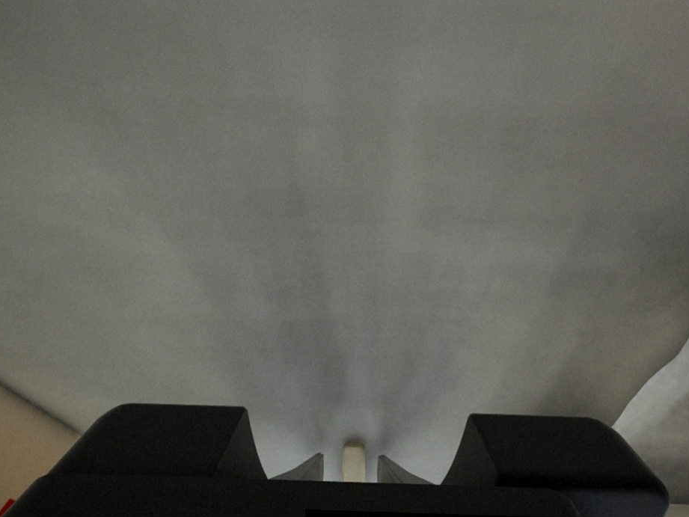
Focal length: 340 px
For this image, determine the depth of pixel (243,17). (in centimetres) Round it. About 6 cm.
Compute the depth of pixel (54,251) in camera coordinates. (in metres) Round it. About 0.10 m.
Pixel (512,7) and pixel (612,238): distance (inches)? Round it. About 2 in.
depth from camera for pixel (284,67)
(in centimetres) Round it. About 7 cm.
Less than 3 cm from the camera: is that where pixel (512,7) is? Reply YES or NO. NO.
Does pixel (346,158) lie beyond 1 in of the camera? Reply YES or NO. YES.
